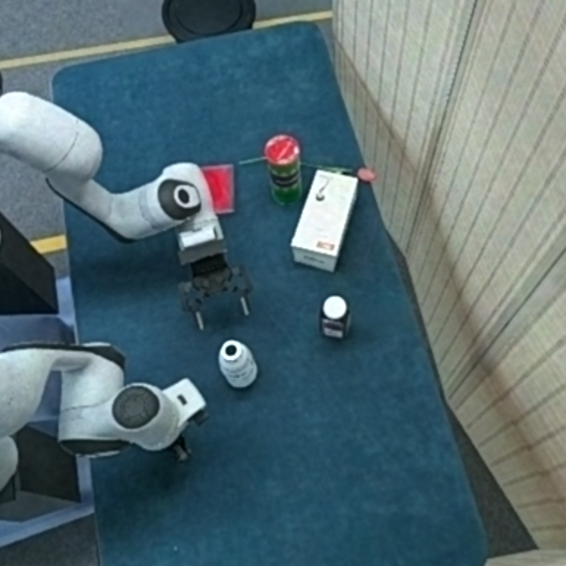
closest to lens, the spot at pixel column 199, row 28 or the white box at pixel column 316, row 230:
The white box at pixel column 316, row 230
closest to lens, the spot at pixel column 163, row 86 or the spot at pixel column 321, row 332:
The spot at pixel column 321, row 332
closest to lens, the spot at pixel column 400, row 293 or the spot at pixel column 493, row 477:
The spot at pixel column 400, row 293
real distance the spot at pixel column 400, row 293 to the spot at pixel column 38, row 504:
3.1 feet
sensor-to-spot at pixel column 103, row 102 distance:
6.1 feet
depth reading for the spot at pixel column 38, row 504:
5.7 feet
